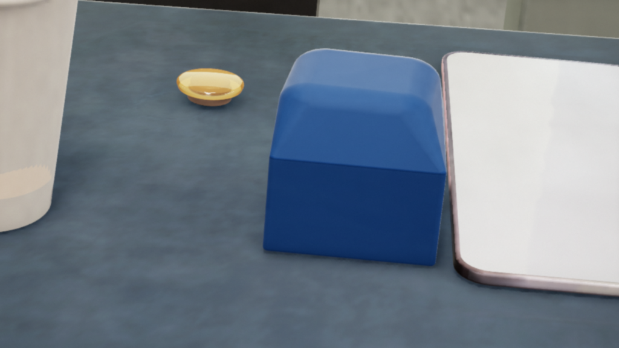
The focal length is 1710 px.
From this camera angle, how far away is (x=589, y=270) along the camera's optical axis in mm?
618

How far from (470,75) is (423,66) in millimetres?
142

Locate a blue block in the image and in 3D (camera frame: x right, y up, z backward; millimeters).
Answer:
[341, 110], at (12, 23, -608)

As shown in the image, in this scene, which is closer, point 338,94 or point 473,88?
point 338,94

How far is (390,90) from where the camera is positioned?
616mm

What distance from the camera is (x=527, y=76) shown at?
78.6 centimetres

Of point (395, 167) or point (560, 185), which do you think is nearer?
point (395, 167)

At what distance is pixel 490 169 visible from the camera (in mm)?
690

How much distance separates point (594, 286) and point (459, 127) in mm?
137

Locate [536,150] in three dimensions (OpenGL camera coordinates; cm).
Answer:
(9.4, 1.0, -71.0)

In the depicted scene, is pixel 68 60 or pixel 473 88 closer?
pixel 68 60

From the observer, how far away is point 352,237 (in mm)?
618

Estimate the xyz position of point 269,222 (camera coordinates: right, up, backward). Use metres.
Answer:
(-0.015, -0.018, -0.617)

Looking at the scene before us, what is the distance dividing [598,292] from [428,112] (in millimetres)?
88

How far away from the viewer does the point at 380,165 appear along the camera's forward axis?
0.606 metres

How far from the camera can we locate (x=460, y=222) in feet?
2.116

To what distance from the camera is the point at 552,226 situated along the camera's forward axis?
0.647 m

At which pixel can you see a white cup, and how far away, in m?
(17, 186), 0.616 m

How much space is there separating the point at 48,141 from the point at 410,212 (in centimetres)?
13.4

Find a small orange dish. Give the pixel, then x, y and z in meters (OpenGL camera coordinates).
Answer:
(219, 84), at (-0.039, 0.039, -0.738)
